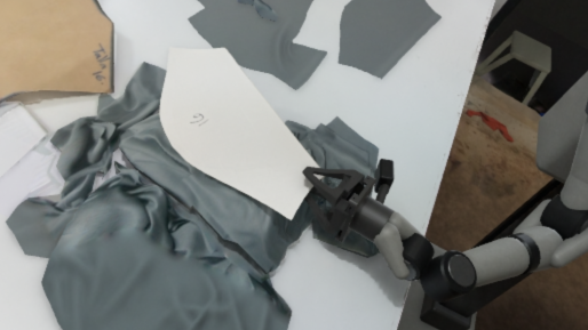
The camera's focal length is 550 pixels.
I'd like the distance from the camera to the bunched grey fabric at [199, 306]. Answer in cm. Roughly 73.5 cm
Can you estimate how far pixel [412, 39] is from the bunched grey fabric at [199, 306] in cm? Roughly 85.5 cm
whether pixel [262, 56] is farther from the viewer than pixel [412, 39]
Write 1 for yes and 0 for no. 0
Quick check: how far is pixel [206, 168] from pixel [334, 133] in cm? Roughly 29.7 cm
